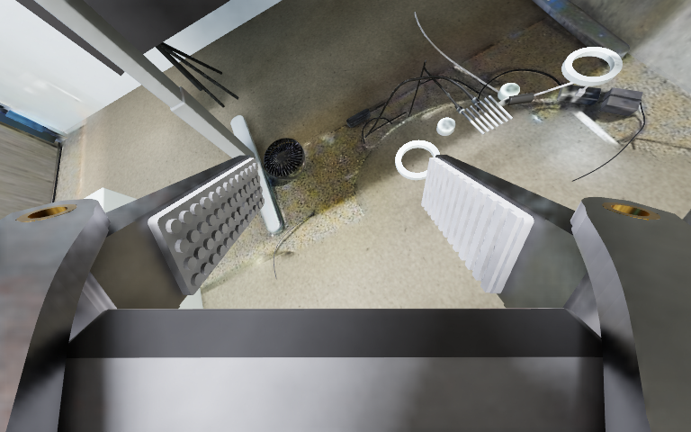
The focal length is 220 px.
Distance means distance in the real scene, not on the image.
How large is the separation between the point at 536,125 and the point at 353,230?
74.5cm

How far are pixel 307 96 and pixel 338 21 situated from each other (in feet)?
1.675

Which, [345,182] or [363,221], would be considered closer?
[363,221]

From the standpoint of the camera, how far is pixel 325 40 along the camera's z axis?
1153 millimetres

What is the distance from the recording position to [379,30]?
3.553ft

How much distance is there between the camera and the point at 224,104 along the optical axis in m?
1.181

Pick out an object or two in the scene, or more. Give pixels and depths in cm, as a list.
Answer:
- black round fan [276,166]: 88.2 cm
- dark grey power supply [626,103]: 68.8 cm

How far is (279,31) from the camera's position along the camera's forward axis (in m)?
1.269

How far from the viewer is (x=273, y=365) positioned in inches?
0.73

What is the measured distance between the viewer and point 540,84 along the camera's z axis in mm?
805

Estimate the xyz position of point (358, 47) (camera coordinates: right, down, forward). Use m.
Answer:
(0.065, -0.841, 1.080)

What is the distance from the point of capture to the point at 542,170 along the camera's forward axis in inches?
28.07

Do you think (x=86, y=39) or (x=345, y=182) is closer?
(x=86, y=39)

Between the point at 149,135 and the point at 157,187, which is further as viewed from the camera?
the point at 149,135

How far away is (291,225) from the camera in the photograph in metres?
0.863

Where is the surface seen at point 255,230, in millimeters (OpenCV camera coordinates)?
(-369, 61, 894)

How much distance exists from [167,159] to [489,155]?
4.939ft

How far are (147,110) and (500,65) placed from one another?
190.0 centimetres
